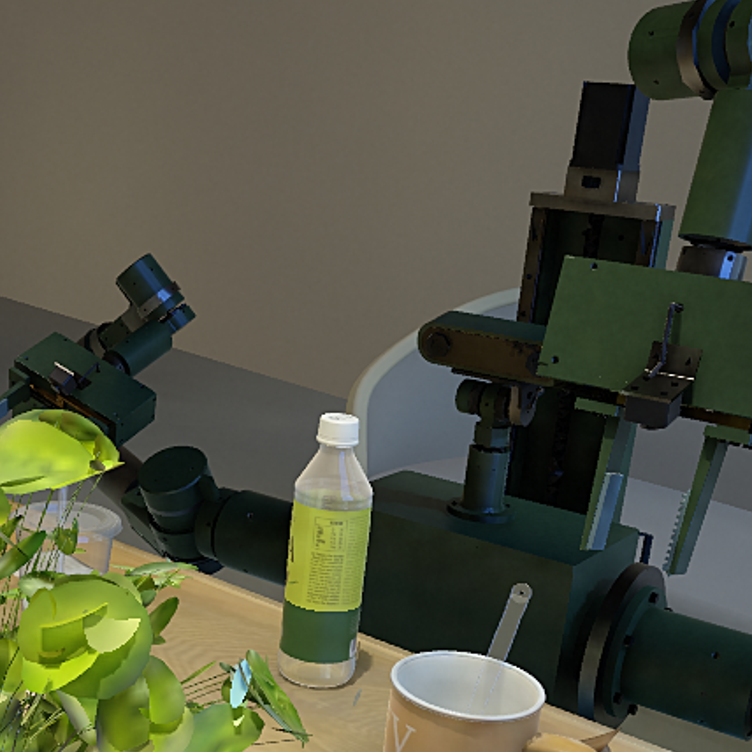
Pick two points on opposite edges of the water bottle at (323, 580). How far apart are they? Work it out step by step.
Physical size ≈ 19.1 cm
Endpoints: (312, 686), (338, 448)
Apparent size = sqrt((338 - 312)^2 + (686 - 448)^2) = 239 px
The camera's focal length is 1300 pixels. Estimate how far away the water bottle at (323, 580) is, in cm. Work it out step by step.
Depth = focal length * physical size / apparent size = 1300 * 19.1 / 239 = 103.9 cm
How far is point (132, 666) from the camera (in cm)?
48.2
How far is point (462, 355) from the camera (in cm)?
124.6
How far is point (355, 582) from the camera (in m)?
1.02
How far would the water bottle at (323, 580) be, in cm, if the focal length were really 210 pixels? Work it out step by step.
Depth = focal length * physical size / apparent size = 210 * 19.1 / 239 = 16.8 cm
